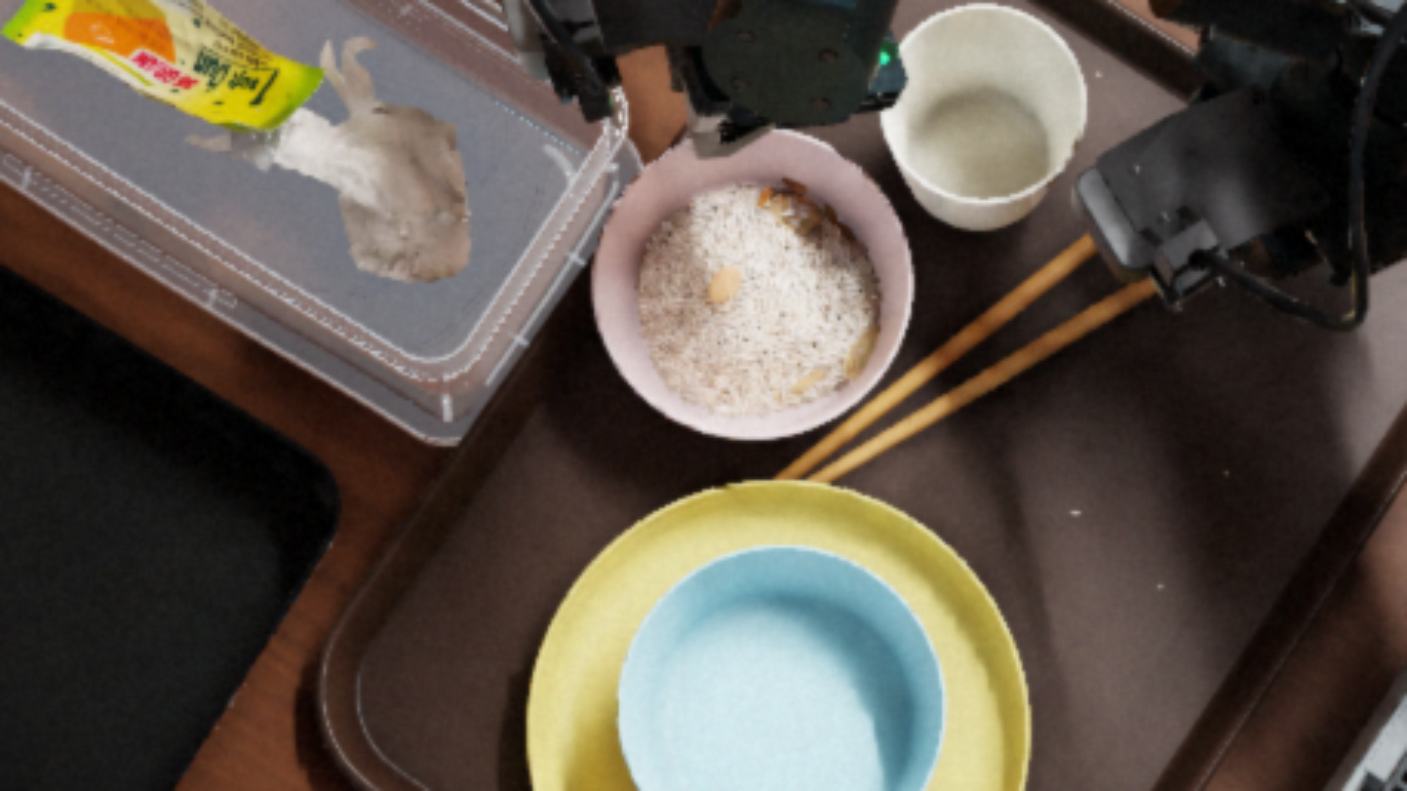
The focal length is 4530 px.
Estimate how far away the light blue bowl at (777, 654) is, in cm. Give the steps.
True size ≈ 11.9 cm
Edges: (616, 709), (944, 709)
Size in pixels = 944 - 616 = 328 px
Depth = focal length * true size / size in pixels = 4530 * 11.9 / 328 = 164.4 cm
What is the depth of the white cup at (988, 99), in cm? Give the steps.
True size ≈ 8.6 cm
Edges: (954, 224), (1013, 9)
Size in pixels = sqrt((1013 - 954)^2 + (224 - 9)^2) = 223 px
Depth = focal length * true size / size in pixels = 4530 * 8.6 / 223 = 174.7 cm
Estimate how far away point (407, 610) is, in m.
1.700
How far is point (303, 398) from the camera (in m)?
1.727
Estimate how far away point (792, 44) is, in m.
1.450
